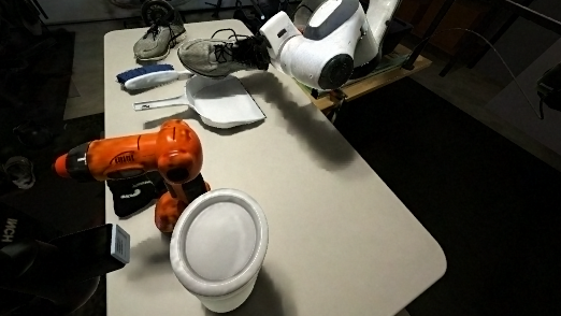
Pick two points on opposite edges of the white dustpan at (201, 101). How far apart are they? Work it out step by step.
True size ≈ 33.3 cm
Edge pixels: (133, 103), (254, 100)
Size in the image = √((254 − 133)² + (103 − 100)²) = 121 px
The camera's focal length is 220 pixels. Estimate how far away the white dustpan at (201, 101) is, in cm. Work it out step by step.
Depth = focal length × true size ÷ size in the image = 220 × 33.3 ÷ 121 = 60.5 cm
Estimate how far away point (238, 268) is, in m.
0.229
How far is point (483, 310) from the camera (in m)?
1.099
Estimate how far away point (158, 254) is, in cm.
40.0
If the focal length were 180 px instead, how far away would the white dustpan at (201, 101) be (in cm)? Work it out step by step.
Depth = focal length × true size ÷ size in the image = 180 × 33.3 ÷ 121 = 49.5 cm
